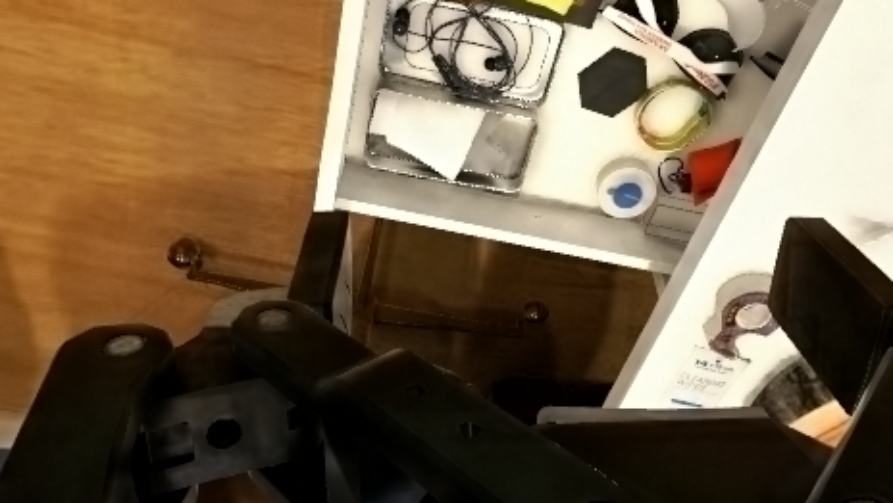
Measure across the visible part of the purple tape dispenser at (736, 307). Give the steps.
Physical size ≈ 5.2 cm
Edge pixels: (721, 286), (756, 334)
Size in the image = √((756 - 721)² + (334 - 286)²) = 59 px
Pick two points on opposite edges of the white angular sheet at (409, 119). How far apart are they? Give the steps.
Physical size ≈ 9.3 cm
Edge pixels: (375, 104), (469, 146)
Size in the image = √((469 - 375)² + (146 - 104)²) = 103 px
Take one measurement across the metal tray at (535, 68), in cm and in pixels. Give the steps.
Physical size ≈ 15.4 cm
Edge pixels: (383, 30), (555, 67)
Size in the image = √((555 - 383)² + (67 - 30)²) = 176 px
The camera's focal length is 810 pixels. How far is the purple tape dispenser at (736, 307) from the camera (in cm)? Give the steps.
Distance = focal length × physical size / size in the image = 810 × 5.2 / 59 = 71.4 cm
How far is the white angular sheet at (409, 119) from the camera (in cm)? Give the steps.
Distance = focal length × physical size / size in the image = 810 × 9.3 / 103 = 73.1 cm
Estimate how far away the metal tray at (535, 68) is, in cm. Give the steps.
Distance = focal length × physical size / size in the image = 810 × 15.4 / 176 = 70.9 cm
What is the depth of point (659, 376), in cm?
75.9
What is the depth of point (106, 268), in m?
1.647
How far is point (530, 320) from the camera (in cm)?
166.0
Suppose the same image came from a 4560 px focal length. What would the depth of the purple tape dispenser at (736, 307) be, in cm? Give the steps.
Distance = focal length × physical size / size in the image = 4560 × 5.2 / 59 = 401.9 cm
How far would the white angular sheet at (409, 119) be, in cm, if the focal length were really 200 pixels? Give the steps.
Distance = focal length × physical size / size in the image = 200 × 9.3 / 103 = 18.1 cm
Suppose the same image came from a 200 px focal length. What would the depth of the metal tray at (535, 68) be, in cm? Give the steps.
Distance = focal length × physical size / size in the image = 200 × 15.4 / 176 = 17.5 cm
